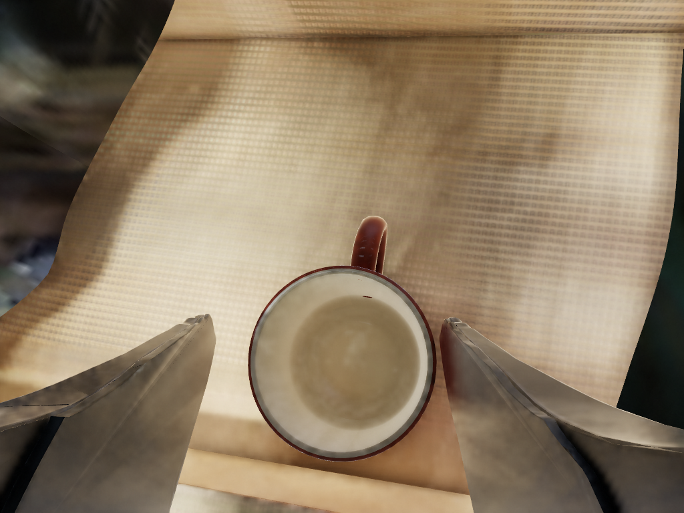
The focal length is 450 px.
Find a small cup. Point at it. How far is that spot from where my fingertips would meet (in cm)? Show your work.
Where the fingertips would meet: at (326, 317), depth: about 13.7 cm
Small cup: at (334, 387), depth: about 18.8 cm
Forward = object depth - fingertip depth = 18.8 - 13.7 = 5.1 cm
Right of the fingertips: about 0.2 cm
Down from the fingertips: about 3.6 cm
Distance = sqrt(forward^2 + right^2 + down^2) = sqrt(5.1^2 + 0.2^2 + 3.6^2) = 6.2 cm
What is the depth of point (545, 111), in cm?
20.7
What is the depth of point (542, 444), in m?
0.075
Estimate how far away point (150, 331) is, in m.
0.212
